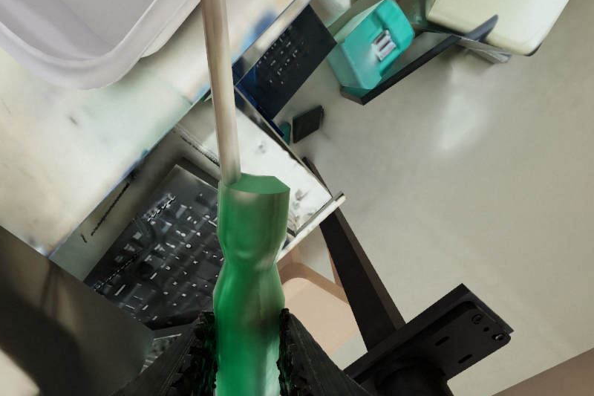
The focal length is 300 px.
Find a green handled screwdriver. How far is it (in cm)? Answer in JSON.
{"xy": [245, 195], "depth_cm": 7.2}
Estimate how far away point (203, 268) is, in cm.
33.3
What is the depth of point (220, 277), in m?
0.088
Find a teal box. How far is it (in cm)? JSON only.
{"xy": [364, 53], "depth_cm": 65.8}
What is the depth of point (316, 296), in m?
0.723
